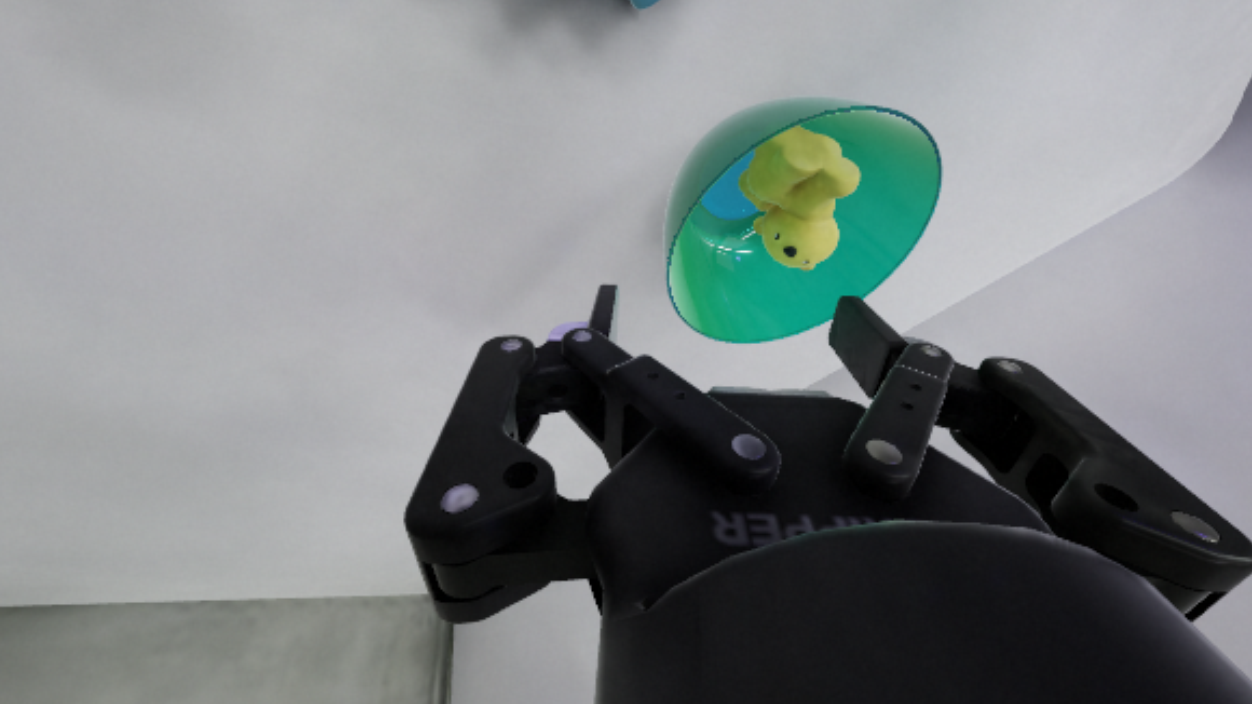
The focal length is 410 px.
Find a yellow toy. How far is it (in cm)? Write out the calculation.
Pixel: (801, 201)
Edge pixels: (770, 256), (817, 134)
Apparent span = sqrt((817 - 770)^2 + (256 - 134)^2) = 131 px
Physical span: about 7.6 cm
Depth = focal length * physical span / apparent span = 410 * 7.6 / 131 = 23.8 cm
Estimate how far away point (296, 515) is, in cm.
45.9
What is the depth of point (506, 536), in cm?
6.9
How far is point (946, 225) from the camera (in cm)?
36.4
